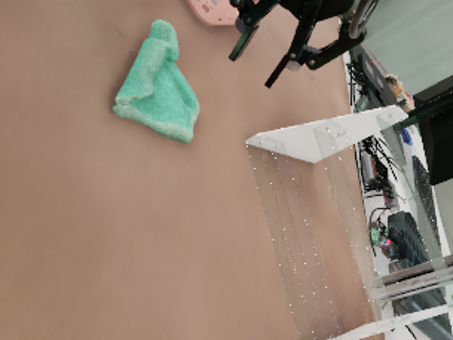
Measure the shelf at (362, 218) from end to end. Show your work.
Actual size ≈ 35.6 cm
Opposite edges: (335, 117), (393, 329)
Apparent size = √((393 − 335)² + (329 − 117)²) = 220 px
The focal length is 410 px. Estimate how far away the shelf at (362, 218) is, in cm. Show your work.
Distance = focal length × actual size / apparent size = 410 × 35.6 / 220 = 66.3 cm
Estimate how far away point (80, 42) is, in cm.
49.2
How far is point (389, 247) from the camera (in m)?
1.001
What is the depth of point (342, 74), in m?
1.331
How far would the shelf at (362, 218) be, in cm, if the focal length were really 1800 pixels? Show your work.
Distance = focal length × actual size / apparent size = 1800 × 35.6 / 220 = 291.3 cm
